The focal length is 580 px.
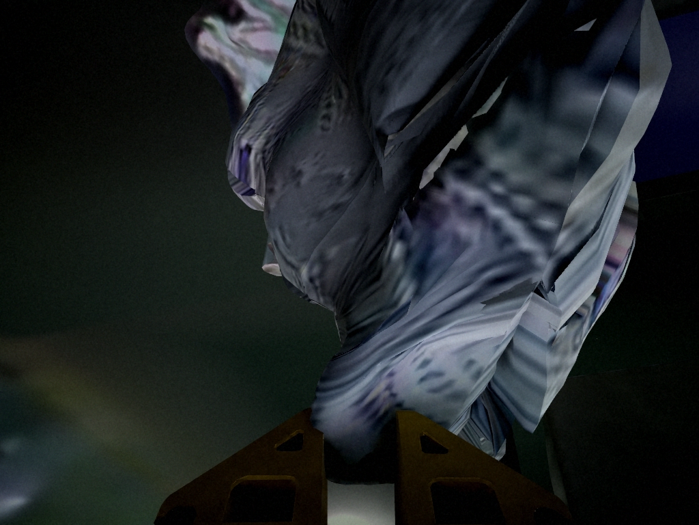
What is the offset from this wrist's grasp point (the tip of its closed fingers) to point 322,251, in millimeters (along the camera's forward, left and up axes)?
(16, 9, 37)

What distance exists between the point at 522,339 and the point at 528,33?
0.197ft

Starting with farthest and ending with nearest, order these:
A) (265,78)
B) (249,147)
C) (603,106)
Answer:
(265,78) → (249,147) → (603,106)

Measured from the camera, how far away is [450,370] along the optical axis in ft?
0.388

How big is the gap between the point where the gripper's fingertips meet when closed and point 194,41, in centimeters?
27.8

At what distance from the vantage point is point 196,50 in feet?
1.094

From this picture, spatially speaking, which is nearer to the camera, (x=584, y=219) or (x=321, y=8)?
(x=584, y=219)

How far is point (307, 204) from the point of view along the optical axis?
0.141 metres

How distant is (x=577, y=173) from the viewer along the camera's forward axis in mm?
100

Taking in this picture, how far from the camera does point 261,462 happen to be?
100 mm

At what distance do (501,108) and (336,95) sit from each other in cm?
5.8

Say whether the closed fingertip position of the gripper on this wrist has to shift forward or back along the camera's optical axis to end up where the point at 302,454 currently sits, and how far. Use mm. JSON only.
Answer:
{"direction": "back", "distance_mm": 21}

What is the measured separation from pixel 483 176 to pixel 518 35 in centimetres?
2.4

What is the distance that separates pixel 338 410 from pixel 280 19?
0.226 metres

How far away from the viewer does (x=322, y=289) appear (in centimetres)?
14.1

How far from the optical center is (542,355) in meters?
0.120

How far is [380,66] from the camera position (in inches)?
4.16

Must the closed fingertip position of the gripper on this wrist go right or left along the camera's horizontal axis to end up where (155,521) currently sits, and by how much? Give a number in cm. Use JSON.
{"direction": "left", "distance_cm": 3.2}

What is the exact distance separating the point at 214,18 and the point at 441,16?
0.793 feet

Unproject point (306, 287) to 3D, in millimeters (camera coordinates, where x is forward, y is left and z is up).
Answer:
(148, 11, -6)

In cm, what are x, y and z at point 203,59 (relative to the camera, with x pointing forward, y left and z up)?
(33.5, 8.4, 11.7)

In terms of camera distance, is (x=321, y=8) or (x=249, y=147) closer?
(x=321, y=8)

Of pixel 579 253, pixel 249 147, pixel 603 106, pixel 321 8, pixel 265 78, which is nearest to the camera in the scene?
pixel 603 106

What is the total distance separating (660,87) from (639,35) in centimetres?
1.1

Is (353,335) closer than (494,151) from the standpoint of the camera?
No

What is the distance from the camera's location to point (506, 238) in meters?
0.112

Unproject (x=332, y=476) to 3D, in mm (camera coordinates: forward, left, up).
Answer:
(113, 3, -42)
